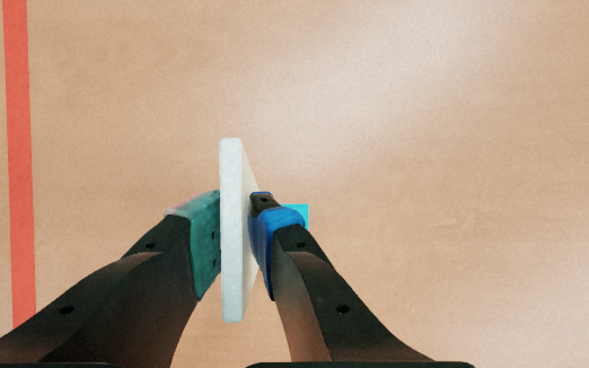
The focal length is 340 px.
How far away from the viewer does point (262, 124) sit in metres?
0.286

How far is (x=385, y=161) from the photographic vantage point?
285mm

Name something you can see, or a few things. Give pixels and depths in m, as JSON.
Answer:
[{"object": "white card", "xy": [242, 274], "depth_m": 0.089}]

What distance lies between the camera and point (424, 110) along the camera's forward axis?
29.2 centimetres

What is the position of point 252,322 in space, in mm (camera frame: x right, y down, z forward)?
(-37, 115, 262)

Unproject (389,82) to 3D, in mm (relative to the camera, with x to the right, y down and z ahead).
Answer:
(71, -73, 295)

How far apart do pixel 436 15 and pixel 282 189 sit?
0.593 ft

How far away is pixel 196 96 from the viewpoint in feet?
0.943

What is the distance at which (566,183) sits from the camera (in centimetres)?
28.8

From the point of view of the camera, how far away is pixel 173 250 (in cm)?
7.9

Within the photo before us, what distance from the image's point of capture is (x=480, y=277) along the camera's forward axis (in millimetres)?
274

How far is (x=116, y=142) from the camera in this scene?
0.917ft

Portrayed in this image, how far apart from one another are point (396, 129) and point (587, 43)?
0.159 meters

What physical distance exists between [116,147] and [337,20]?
0.668ft

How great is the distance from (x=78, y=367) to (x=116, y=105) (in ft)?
0.943
